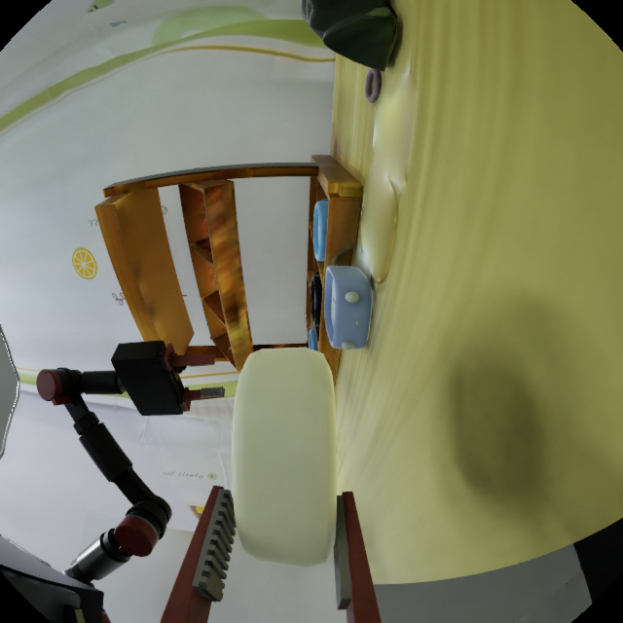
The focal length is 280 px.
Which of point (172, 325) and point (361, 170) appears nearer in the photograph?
point (361, 170)

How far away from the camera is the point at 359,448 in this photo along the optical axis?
350mm

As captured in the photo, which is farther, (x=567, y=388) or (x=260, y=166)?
(x=260, y=166)

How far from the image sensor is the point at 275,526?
67 mm

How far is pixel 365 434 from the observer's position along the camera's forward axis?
1.061ft

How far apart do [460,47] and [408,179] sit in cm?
10.8

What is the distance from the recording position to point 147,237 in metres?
0.432

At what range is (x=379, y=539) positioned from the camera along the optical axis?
0.242 m

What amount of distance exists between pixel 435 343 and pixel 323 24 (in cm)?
28.5

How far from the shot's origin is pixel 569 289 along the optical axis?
65 mm

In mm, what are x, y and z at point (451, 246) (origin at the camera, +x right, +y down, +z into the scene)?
(79, -36, 141)

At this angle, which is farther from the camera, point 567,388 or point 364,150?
point 364,150

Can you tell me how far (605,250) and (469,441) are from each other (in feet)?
0.371

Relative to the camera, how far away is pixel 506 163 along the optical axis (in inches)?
3.40

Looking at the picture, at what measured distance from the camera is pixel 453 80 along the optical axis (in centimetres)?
10.4

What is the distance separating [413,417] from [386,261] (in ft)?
0.450

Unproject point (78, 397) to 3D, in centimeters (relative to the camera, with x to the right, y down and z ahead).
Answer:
(-40.4, 14.9, 35.0)

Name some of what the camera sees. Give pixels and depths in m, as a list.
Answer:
- cream square alarm clock [288, 504]: 0.068 m
- purple ring [373, 99]: 0.218 m
- light blue square alarm clock [347, 298]: 0.284 m
